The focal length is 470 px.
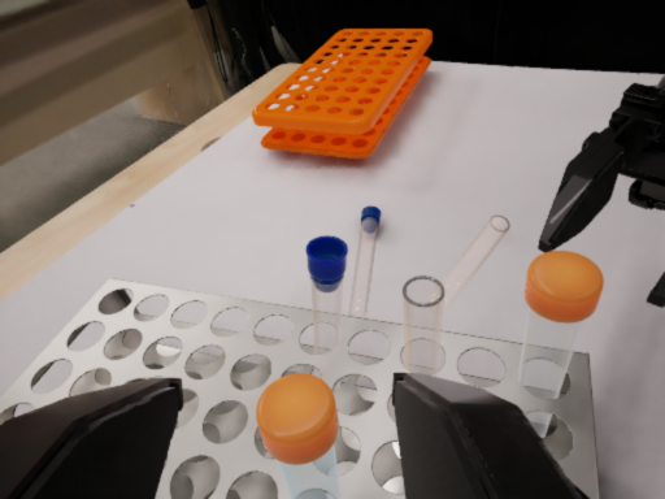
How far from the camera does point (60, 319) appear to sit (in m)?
0.35

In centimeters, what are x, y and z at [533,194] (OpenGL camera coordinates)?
(16.4, 4.5, -38.2)

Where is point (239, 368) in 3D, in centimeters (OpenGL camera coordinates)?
(-5.5, -7.0, -27.6)

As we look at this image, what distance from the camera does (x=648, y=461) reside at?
0.22 m

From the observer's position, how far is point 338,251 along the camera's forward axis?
0.613 feet

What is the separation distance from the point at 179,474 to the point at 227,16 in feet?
4.85

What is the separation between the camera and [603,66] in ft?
4.14

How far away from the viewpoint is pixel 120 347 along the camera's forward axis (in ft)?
0.86

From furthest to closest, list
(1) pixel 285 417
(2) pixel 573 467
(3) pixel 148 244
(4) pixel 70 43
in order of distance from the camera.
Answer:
(4) pixel 70 43
(3) pixel 148 244
(2) pixel 573 467
(1) pixel 285 417

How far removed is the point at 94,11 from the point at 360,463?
1.71 meters

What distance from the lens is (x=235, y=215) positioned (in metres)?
0.42

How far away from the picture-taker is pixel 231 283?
35.4cm

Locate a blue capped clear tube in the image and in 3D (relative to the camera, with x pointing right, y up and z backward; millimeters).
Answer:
(329, 302), at (-1, -21, -189)

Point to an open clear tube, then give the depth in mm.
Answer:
[473,252], 320 mm

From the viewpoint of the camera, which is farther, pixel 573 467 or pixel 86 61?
pixel 86 61

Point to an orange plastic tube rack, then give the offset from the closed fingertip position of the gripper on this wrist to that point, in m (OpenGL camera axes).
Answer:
(309, 126), offset (-0.015, 0.137, -0.354)

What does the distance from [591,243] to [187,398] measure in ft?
0.94

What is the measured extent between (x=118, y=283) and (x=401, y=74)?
13.81 inches

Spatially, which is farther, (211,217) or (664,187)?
(211,217)

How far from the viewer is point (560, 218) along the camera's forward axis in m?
0.18
